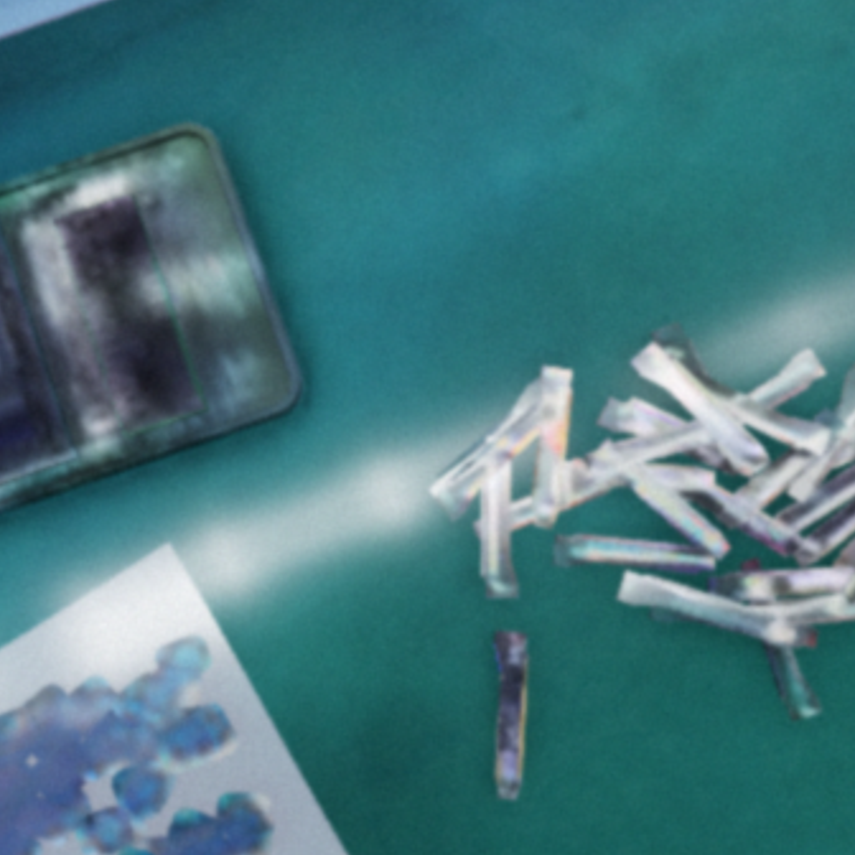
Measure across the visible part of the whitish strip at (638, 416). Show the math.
True span ≈ 2.0 cm
Opposite edges: (601, 412), (684, 421)
Span in pixels = sqrt((684 - 601)^2 + (421 - 412)^2) = 83 px
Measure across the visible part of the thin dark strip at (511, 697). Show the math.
True span ≈ 3.8 cm
Opposite edges: (511, 631), (511, 798)
Span in pixels = 798 - 631 = 167 px
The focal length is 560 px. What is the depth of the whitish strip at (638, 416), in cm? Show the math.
Distance = focal length * true span / span in pixels = 560 * 2.0 / 83 = 13.5 cm
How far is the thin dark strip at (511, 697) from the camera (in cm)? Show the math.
Distance = focal length * true span / span in pixels = 560 * 3.8 / 167 = 12.7 cm
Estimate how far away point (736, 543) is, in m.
0.133
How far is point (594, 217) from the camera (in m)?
0.137
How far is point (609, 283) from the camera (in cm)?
13.6
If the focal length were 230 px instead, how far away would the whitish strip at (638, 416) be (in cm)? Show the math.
Distance = focal length * true span / span in pixels = 230 * 2.0 / 83 = 5.5 cm
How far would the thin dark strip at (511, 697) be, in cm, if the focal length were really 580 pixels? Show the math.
Distance = focal length * true span / span in pixels = 580 * 3.8 / 167 = 13.2 cm
